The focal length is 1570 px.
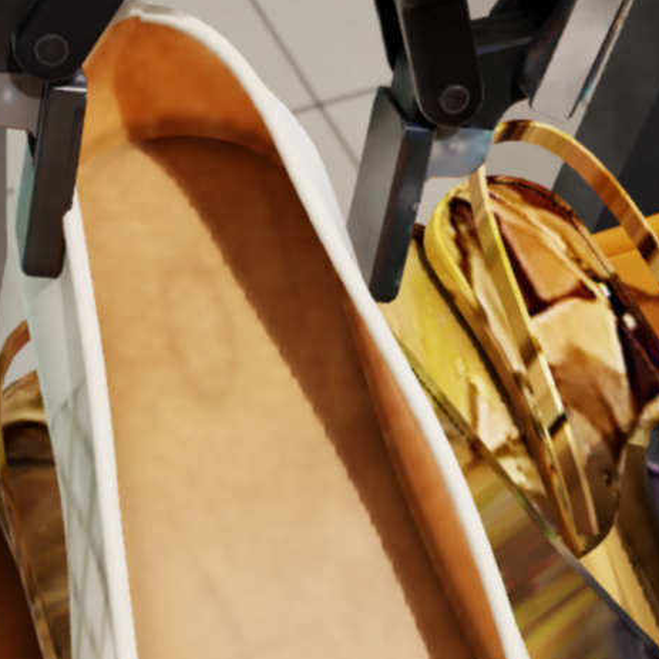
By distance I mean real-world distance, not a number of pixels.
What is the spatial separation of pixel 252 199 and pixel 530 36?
0.243 feet

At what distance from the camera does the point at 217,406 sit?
0.306 metres

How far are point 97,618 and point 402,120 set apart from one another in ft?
0.333

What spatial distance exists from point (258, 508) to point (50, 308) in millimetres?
55

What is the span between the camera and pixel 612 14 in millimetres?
275

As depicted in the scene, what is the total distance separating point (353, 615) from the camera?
296 mm

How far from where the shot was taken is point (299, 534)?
0.982ft

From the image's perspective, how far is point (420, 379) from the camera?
16.37 inches

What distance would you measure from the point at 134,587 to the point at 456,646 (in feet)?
0.199

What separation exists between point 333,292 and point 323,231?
0.130 ft

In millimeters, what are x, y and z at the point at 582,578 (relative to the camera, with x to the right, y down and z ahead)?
(63, 61, 388)

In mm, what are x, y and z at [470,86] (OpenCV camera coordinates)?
(25, -43, 277)

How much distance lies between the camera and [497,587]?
0.269 metres

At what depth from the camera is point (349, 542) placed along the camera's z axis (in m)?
0.300

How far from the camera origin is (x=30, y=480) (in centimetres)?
42.4

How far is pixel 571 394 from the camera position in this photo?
0.455 meters

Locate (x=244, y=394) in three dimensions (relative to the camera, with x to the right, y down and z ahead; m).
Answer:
(-0.016, 0.013, 0.308)
